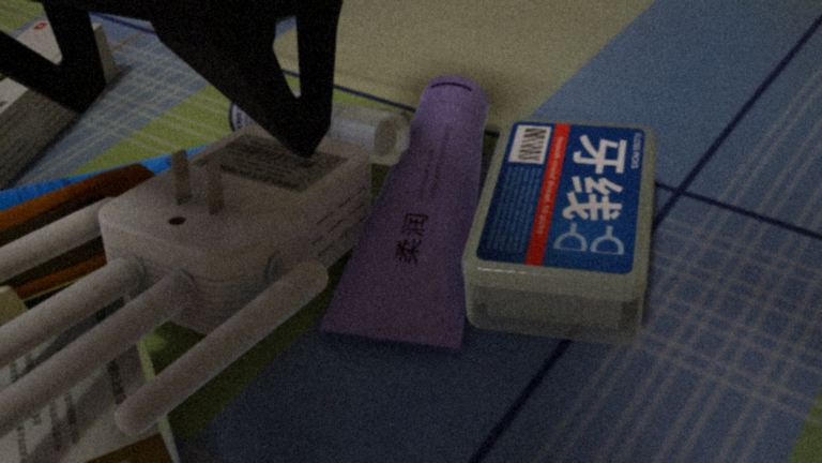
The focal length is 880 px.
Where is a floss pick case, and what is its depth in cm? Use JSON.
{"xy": [584, 247], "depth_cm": 26.8}
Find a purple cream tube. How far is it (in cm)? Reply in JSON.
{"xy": [440, 162], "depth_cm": 31.8}
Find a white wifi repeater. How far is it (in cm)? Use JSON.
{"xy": [273, 234], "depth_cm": 26.3}
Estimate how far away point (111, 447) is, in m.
0.222
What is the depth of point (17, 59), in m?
0.257
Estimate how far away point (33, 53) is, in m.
0.262
